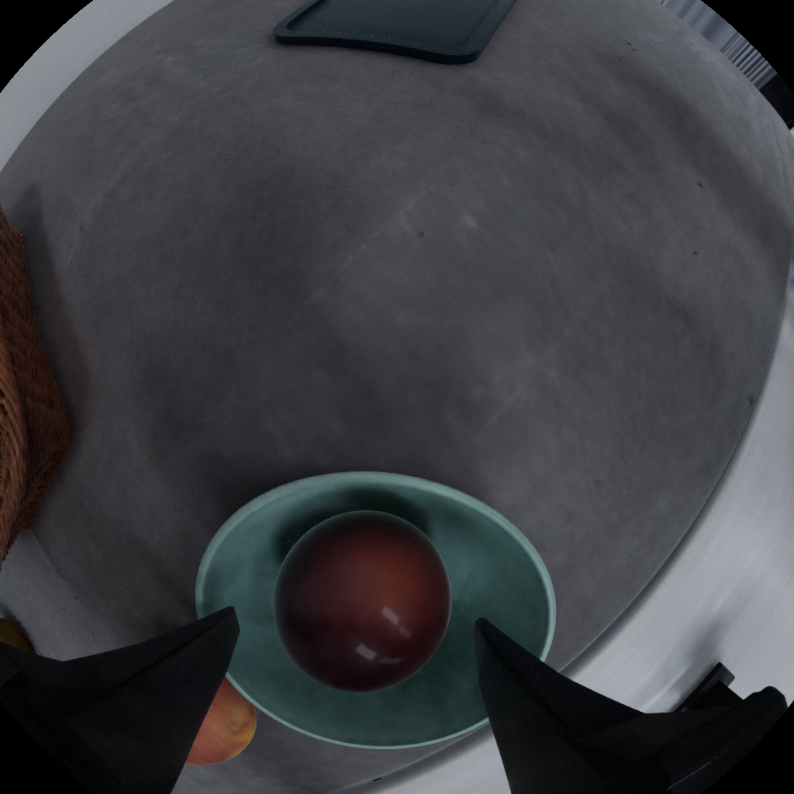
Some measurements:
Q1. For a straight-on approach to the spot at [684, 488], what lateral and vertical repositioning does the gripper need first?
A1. 0.181 metres to the right, 0.018 metres up

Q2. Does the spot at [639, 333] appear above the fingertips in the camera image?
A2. yes

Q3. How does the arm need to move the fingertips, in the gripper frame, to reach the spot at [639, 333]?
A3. 0.141 metres to the right, 0.105 metres up, 0.065 metres forward

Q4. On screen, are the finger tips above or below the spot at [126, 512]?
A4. below

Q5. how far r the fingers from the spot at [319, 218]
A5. 0.174 metres

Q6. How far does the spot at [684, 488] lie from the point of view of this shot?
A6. 0.147 metres

